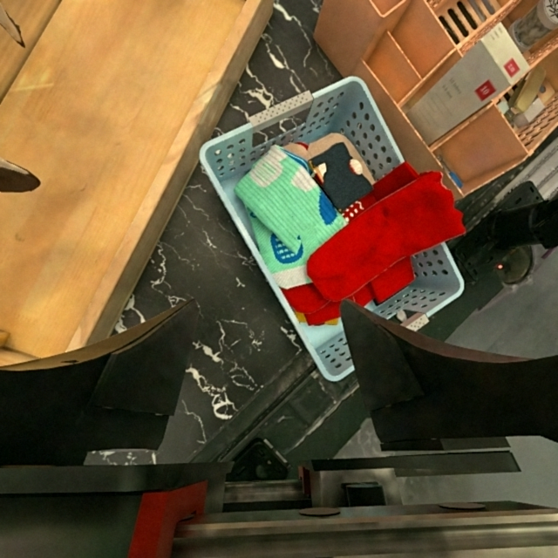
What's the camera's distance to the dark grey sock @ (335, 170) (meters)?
0.285 meters
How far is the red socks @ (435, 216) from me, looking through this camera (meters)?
0.255 meters
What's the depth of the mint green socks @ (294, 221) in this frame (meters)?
0.286 meters
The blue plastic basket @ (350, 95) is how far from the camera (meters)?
0.285 meters
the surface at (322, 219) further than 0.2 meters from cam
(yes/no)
yes
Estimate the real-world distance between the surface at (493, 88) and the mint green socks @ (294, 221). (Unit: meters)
0.258 meters
